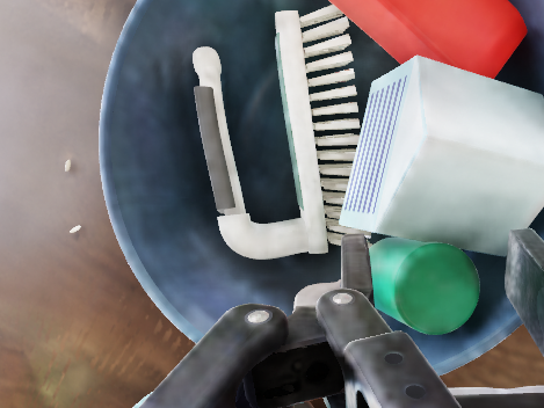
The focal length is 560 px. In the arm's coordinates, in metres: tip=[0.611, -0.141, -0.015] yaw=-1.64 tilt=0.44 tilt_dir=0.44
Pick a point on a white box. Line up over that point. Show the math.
White box: pixel (499, 146)
Where the gripper would land: (436, 258)
Error right in the picture ~ 0.021 m
Error up in the picture ~ 0.033 m
Picture right, in the arm's axes = (cos(yaw), sin(yaw)) = (cos(-1.64), sin(-1.64)) = (-0.069, -0.998)
Picture up, in the arm's axes = (-sin(yaw), cos(yaw)) = (0.998, -0.069)
Move = error right * picture right + error up * picture up = 0.021 * (-0.069, -0.998) + 0.033 * (0.998, -0.069) = (0.031, -0.023) m
Goal = tip + move = (0.611, -0.141) + (0.031, -0.023) = (0.642, -0.164) m
Distance to move = sqrt(0.031**2 + (-0.023)**2) = 0.039 m
Lined up to begin with (within 0.02 m)? 0.039 >= 0.02, so no
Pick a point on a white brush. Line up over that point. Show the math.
White brush: pixel (305, 167)
Where the gripper would land: (436, 258)
Error right in the picture ~ -0.053 m
Error up in the picture ~ 0.035 m
Picture right, in the arm's axes = (cos(yaw), sin(yaw)) = (cos(-1.64), sin(-1.64)) = (-0.069, -0.998)
Picture up, in the arm's axes = (-sin(yaw), cos(yaw)) = (0.998, -0.069)
Move = error right * picture right + error up * picture up = -0.053 * (-0.069, -0.998) + 0.035 * (0.998, -0.069) = (0.039, 0.050) m
Goal = tip + move = (0.611, -0.141) + (0.039, 0.050) = (0.650, -0.091) m
Distance to move = sqrt(0.039**2 + 0.050**2) = 0.063 m
Lined up to begin with (within 0.02 m)? 0.063 >= 0.02, so no
